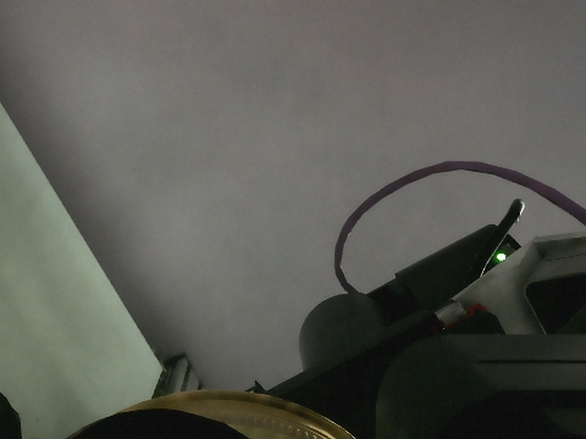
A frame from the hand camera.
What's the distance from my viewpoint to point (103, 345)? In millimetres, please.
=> 534 millimetres from the camera.
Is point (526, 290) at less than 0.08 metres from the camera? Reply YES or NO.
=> NO
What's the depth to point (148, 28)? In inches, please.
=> It's roughly 26.6 inches from the lens.
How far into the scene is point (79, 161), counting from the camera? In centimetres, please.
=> It's 69.4 centimetres away.
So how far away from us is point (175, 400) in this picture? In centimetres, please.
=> 10.8 centimetres, roughly.
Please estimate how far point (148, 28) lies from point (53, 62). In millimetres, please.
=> Just about 124 millimetres.
